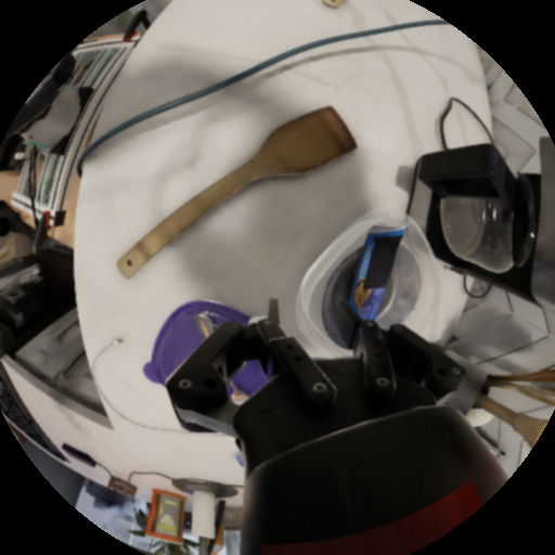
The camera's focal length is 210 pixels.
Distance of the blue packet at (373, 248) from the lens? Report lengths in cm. Looks like 18.4 centimetres.
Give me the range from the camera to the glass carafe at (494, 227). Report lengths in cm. It's about 11.2 centimetres away.
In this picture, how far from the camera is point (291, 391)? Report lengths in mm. Its depth is about 71 millimetres.
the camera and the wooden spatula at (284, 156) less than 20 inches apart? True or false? true
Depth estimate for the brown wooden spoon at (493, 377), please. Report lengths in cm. The camera is 16.0 centimetres from the brown wooden spoon at (493, 377).
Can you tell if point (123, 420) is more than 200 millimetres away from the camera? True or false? true
